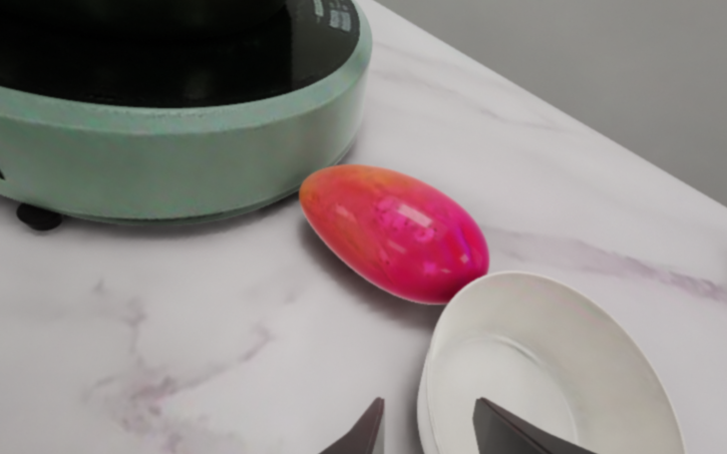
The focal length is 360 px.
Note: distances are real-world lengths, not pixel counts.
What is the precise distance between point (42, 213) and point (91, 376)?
0.276ft

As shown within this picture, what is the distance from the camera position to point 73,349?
0.16 m

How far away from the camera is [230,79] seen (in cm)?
18.8

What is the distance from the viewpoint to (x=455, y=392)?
6.91 inches

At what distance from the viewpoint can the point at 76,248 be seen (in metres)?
0.19

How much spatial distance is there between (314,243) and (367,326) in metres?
0.06

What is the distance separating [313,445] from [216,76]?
0.18 m

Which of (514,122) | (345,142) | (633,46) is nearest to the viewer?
(345,142)

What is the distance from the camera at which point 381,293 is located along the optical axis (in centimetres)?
20.6

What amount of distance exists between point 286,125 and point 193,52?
0.189 feet

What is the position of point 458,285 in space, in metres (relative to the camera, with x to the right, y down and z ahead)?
(0.048, 0.029, 0.172)

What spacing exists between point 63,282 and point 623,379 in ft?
0.88

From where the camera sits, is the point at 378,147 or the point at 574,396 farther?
the point at 378,147

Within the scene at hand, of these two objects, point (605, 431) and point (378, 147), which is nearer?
point (605, 431)

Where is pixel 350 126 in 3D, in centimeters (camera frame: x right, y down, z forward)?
(-0.6, -6.5, 24.8)

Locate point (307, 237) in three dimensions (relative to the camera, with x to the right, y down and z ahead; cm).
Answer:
(-3.2, 0.7, 22.0)

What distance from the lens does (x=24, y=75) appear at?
6.27 inches

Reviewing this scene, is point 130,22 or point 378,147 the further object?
point 378,147

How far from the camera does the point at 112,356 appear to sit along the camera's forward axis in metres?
0.16

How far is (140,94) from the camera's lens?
0.549 ft

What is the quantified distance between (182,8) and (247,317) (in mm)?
143

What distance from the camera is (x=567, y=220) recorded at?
0.28m

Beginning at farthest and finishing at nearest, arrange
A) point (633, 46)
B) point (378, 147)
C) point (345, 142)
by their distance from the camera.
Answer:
point (633, 46), point (378, 147), point (345, 142)
